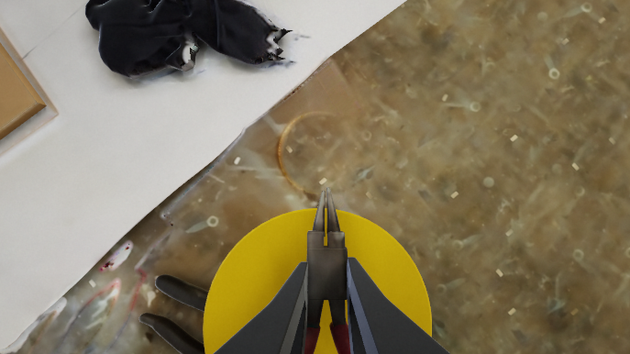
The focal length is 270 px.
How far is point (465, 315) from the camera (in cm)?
26.2
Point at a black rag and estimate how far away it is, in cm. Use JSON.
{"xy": [119, 7], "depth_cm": 26.2}
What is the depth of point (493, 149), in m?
0.27
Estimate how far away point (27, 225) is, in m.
0.27
